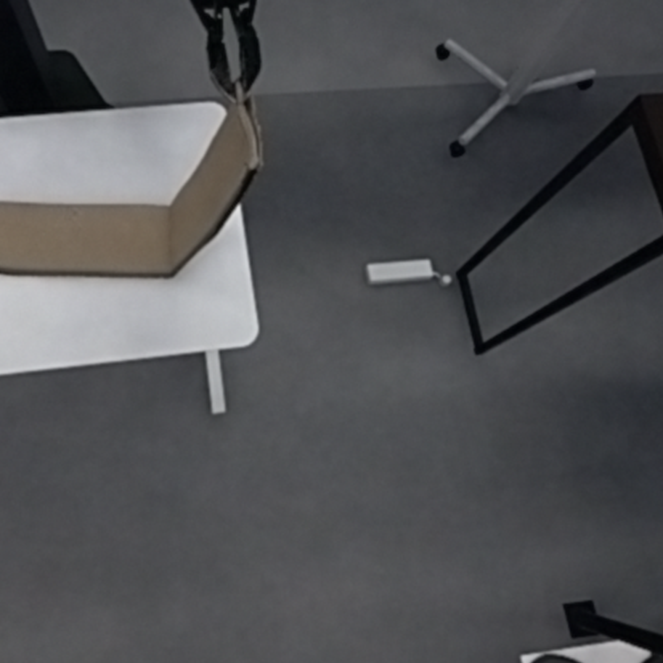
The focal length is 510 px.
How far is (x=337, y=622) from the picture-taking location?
63.37 inches

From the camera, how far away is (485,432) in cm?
191.3

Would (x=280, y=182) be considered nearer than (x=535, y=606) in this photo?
No

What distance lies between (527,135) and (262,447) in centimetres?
173.6

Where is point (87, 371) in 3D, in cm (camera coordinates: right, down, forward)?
(-86.1, 13.9, 166.5)

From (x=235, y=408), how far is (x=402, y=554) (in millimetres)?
725

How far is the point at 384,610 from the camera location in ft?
5.421

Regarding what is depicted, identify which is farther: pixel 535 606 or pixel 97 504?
pixel 535 606

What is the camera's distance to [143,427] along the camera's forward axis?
5.417 ft

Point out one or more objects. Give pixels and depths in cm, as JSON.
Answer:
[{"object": "long tan slab", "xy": [142, 249], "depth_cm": 101.0}]

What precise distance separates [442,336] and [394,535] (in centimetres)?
73.2

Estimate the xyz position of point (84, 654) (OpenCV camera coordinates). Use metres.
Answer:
(-0.750, 0.974, 1.412)

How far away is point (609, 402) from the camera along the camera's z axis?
2.053 metres

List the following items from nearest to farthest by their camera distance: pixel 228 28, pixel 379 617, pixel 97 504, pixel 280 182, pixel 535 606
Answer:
pixel 97 504 < pixel 379 617 < pixel 535 606 < pixel 280 182 < pixel 228 28

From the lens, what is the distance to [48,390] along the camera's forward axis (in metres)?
1.615

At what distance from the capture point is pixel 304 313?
75.04 inches

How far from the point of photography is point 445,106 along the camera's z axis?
2.340m

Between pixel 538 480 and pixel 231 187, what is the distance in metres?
1.580
